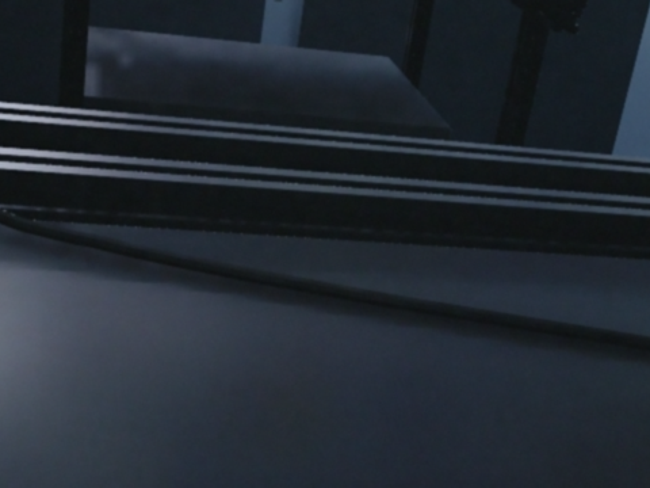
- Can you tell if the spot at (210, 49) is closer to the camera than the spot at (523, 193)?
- Nope
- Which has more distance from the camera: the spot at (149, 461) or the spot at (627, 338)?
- Probably the spot at (627, 338).
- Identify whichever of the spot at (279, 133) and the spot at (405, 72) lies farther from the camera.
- I'd go with the spot at (405, 72).
